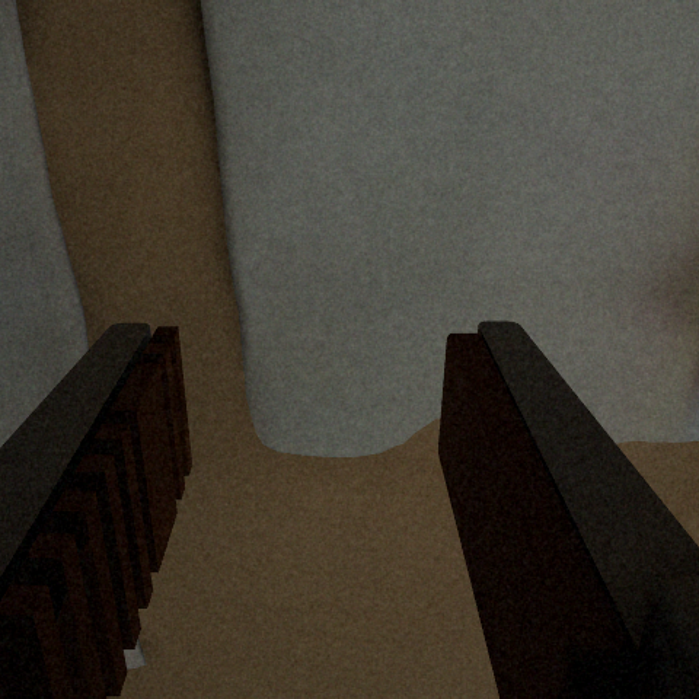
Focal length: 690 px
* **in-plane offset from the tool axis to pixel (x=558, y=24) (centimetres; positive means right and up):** [5, 3]
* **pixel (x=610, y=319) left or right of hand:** right
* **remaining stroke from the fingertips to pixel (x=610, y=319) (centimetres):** 10
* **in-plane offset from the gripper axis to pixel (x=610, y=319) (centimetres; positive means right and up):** [7, -3]
